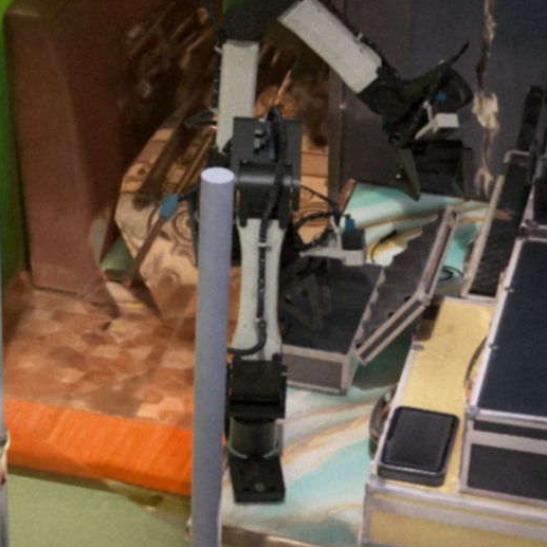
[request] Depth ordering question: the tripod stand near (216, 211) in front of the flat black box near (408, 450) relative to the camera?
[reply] yes
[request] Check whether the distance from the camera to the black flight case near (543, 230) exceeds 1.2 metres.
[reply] yes
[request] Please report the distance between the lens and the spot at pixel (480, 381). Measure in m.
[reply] 2.57 metres
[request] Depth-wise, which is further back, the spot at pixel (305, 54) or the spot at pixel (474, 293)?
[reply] the spot at pixel (305, 54)
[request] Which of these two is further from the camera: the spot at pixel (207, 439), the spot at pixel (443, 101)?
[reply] the spot at pixel (443, 101)
